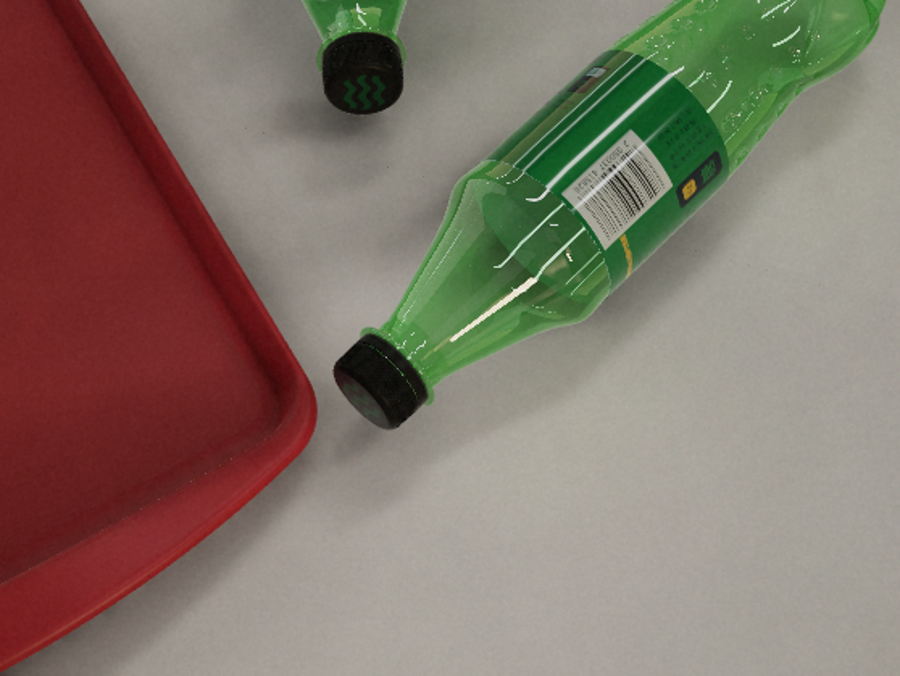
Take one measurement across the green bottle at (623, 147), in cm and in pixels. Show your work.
True size: about 6.1 cm
Edges: (563, 85), (690, 217)
Apparent size = sqrt((690 - 563)^2 + (217 - 85)^2) = 183 px
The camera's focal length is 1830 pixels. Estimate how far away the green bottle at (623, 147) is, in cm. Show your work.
Depth = focal length * true size / apparent size = 1830 * 6.1 / 183 = 61.0 cm
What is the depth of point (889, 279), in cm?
61.7
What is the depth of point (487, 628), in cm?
56.4
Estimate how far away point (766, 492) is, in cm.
57.8
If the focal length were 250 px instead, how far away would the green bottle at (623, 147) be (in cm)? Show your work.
Depth = focal length * true size / apparent size = 250 * 6.1 / 183 = 8.3 cm
